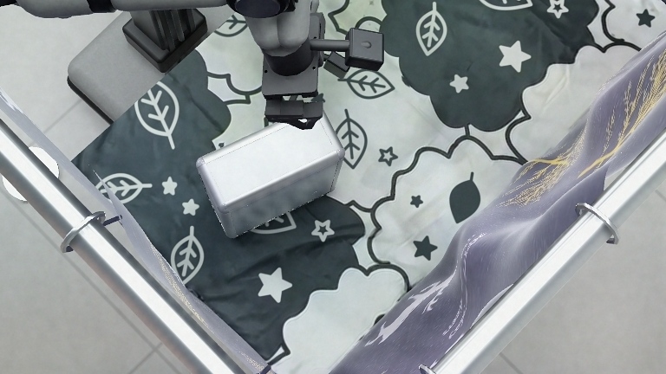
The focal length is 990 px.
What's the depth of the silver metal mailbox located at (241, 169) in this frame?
1.50 meters

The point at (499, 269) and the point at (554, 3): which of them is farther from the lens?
the point at (554, 3)

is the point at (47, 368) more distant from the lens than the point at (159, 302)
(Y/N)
Y

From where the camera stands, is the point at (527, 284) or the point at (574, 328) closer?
the point at (527, 284)

